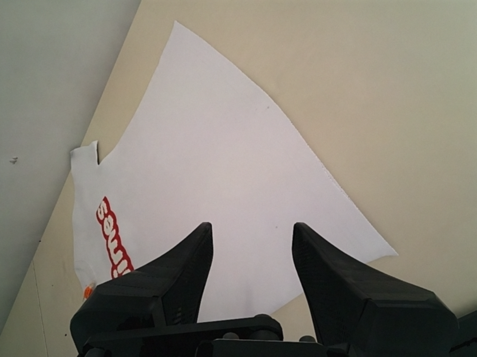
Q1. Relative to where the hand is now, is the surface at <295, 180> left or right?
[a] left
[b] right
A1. b

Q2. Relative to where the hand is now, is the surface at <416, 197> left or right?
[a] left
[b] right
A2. b

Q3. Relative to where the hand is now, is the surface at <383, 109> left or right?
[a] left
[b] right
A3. b

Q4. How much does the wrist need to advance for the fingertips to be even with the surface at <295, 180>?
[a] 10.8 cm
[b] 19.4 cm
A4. a

